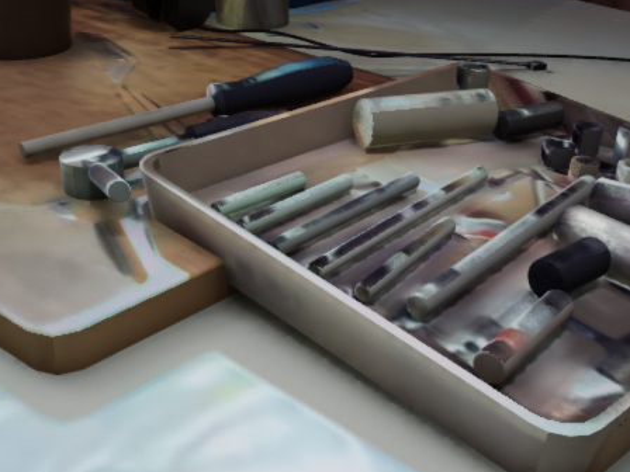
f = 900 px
Question: need distance the long metal rod seen at [452, 278] to the short metal cylinder seen at [511, 353]
Report lengths in centimeters. Answer in a sentence.
Answer: The Euclidean distance from the long metal rod seen at [452, 278] to the short metal cylinder seen at [511, 353] measures 6.8 cm.

Question: Before I do anything, I need to know how wide the short metal cylinder seen at [511, 353] is. Report lengths in centimeters. Answer in a sentence.
Answer: For the short metal cylinder seen at [511, 353], the width is 1.6 cm.

Question: Please report the distance between the lens and the short metal cylinder seen at [511, 353]. Report lengths in centimeters. Answer in a sentence.
Answer: The distance from the camera to the short metal cylinder seen at [511, 353] is 37.7 cm.

Question: depth from camera for the long metal rod seen at [452, 278]
Report lengths in centimeters. Answer in a sentence.
Answer: Relative to the camera, the long metal rod seen at [452, 278] sits at a depth of 43.2 cm.

